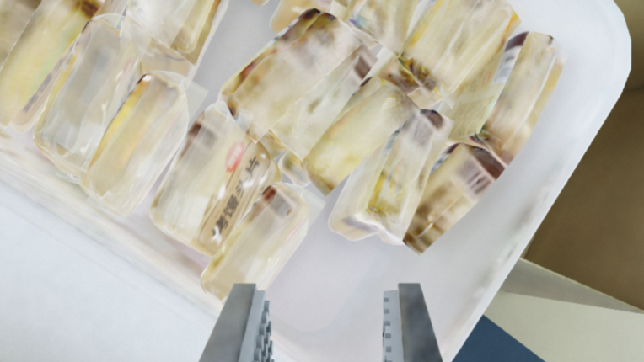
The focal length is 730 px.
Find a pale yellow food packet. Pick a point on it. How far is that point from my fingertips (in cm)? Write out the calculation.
Where the fingertips would meet: pixel (327, 337), depth ≈ 15.6 cm
Pale yellow food packet: pixel (279, 239), depth ≈ 28.3 cm
Ahead = object depth - fingertip depth = 28.3 - 15.6 = 12.7 cm
Right of the fingertips ≈ -2.5 cm
Down from the fingertips ≈ -2.3 cm
Total distance = sqrt(ahead^2 + right^2 + down^2) = sqrt(12.7^2 + (-2.5)^2 + (-2.3)^2) = 13.1 cm
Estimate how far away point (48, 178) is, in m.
0.322
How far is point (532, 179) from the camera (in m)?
0.318
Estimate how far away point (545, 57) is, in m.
0.319
